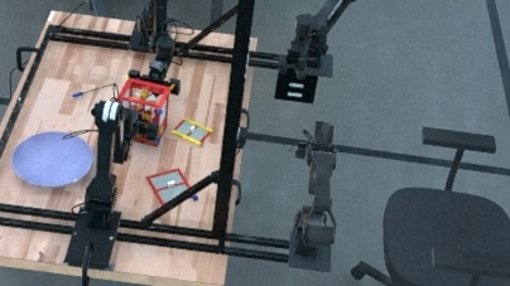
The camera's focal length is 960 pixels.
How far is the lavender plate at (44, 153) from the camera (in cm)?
296.2
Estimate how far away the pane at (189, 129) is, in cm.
345.0
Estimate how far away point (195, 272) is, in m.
2.748
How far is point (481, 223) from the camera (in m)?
3.388
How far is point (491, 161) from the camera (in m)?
4.382
